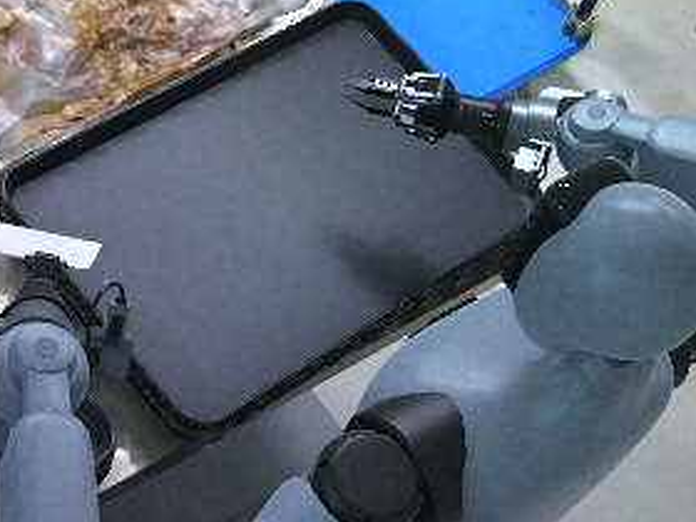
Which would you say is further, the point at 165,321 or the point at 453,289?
the point at 453,289

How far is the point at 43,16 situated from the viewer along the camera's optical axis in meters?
2.405

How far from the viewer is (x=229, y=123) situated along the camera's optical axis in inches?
94.48

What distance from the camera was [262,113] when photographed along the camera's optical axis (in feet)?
7.946

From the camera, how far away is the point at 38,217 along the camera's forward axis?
7.384ft

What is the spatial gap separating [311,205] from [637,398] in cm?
71.6

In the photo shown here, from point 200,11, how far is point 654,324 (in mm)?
1097

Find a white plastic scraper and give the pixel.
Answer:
(85,252)

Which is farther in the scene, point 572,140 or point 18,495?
point 572,140

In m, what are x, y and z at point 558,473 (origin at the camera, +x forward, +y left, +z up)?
(1.746, -0.190, -0.192)

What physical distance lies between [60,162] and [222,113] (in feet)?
0.735

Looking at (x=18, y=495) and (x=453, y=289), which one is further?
(x=453, y=289)

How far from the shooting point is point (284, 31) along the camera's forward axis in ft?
8.097

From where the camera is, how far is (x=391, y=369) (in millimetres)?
1802

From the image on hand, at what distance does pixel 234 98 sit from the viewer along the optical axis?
7.949ft

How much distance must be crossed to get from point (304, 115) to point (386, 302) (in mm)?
280

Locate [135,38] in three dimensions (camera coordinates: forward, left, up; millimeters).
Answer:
(2473, 272, 285)

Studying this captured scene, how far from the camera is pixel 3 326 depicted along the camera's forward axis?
1.805m
